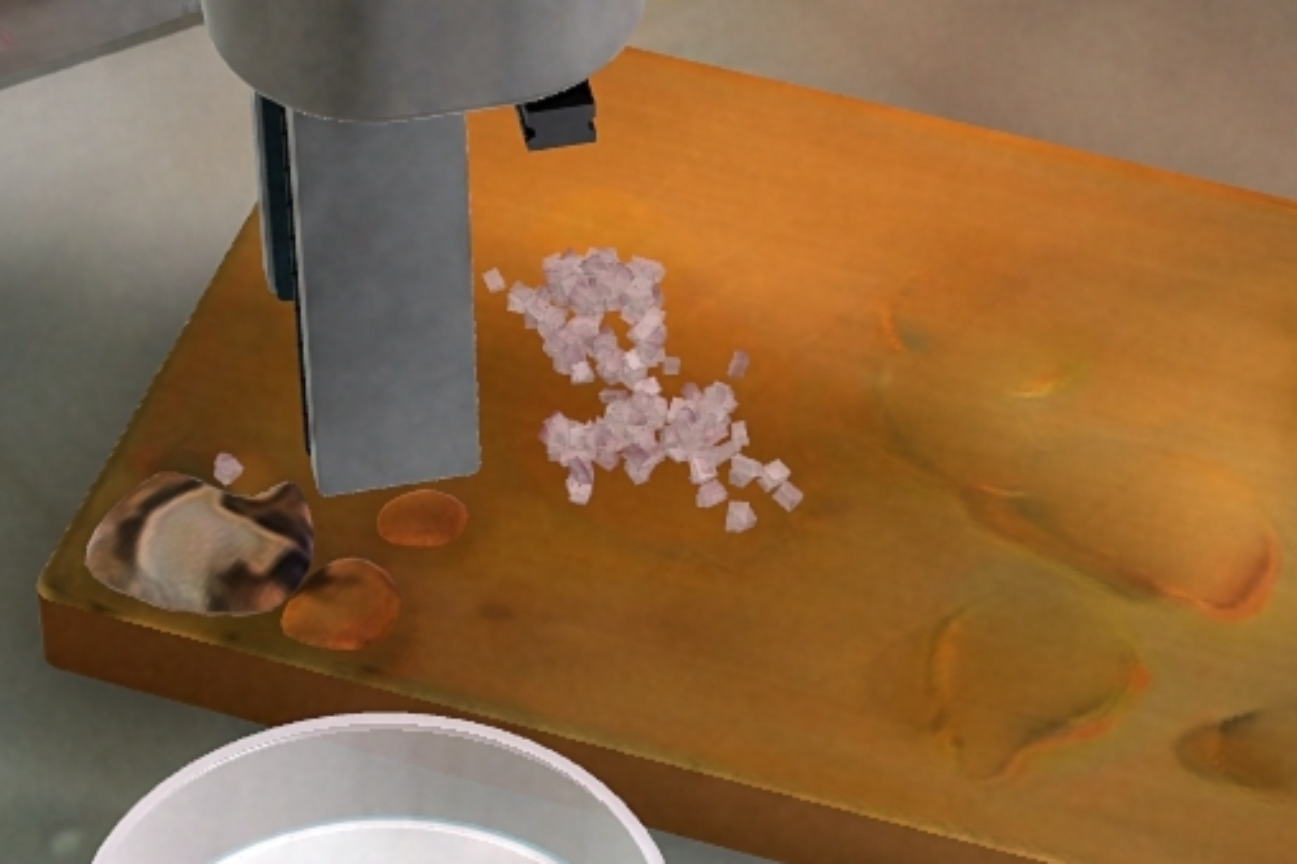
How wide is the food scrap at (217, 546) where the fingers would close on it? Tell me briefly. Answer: To fit around the food scrap at (217, 546), the fingers should spread 30 millimeters.
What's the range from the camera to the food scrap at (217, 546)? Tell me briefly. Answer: The food scrap at (217, 546) is at a depth of 806 millimeters.
